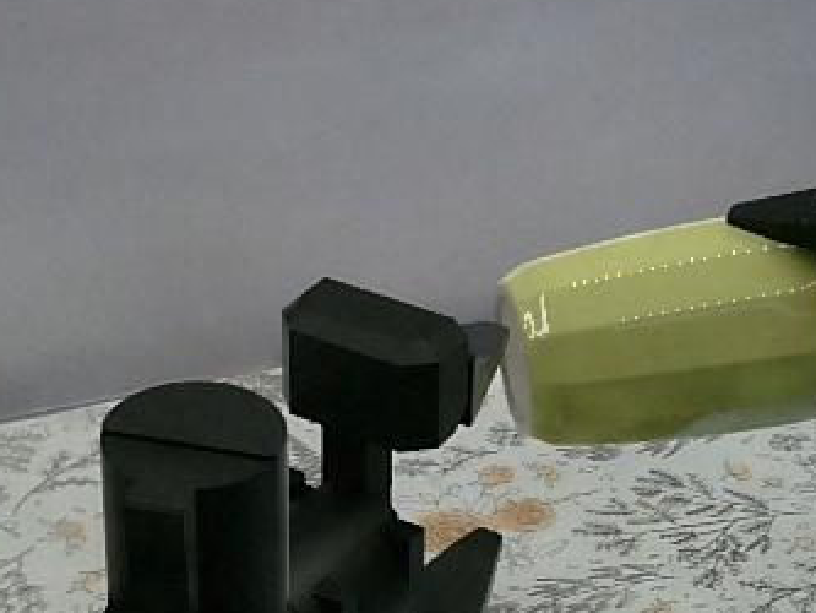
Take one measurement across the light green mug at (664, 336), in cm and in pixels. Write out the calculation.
True span ≈ 8.0 cm
Edge pixels: (651, 230), (677, 438)
Span in the image = √((677 - 651)² + (438 - 230)²) = 210 px
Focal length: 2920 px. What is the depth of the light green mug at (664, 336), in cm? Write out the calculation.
Distance from the camera = focal length · true span / span in the image = 2920 · 8.0 / 210 = 111.2 cm
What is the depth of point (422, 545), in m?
0.97
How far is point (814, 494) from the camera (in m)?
1.51
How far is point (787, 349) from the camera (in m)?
1.09
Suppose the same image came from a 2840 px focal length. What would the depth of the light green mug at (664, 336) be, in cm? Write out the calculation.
Distance from the camera = focal length · true span / span in the image = 2840 · 8.0 / 210 = 108.2 cm
